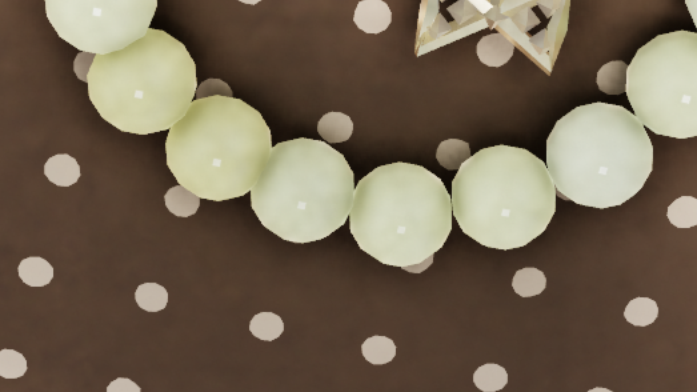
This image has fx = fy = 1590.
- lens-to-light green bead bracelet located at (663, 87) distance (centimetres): 14
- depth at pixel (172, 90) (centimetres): 15
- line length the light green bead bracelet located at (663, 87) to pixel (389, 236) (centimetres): 3
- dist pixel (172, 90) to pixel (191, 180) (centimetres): 1
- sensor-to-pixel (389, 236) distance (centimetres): 15
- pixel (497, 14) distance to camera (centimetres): 15
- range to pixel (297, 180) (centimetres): 15
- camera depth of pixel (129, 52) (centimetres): 15
